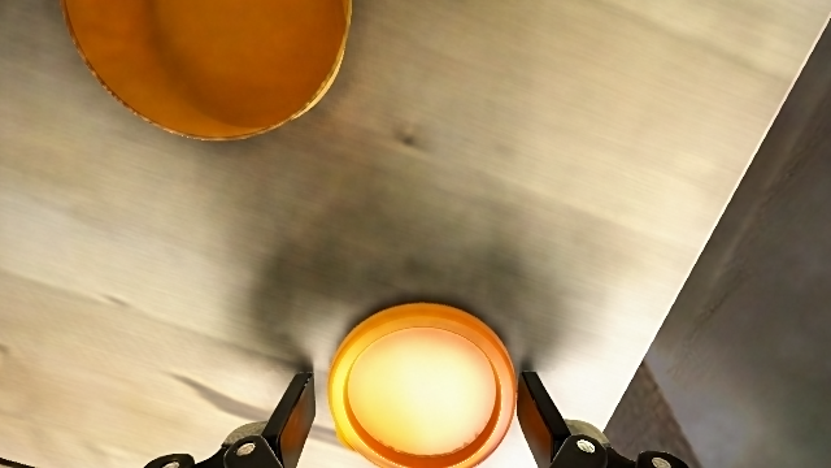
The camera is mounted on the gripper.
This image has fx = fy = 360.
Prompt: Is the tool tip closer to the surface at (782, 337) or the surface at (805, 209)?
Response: The surface at (782, 337).

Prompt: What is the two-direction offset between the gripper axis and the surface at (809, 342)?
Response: Right 29.9cm, then down 4.0cm.

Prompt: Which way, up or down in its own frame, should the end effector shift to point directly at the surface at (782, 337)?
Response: Down.

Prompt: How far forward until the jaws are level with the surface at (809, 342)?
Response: 10.2cm.

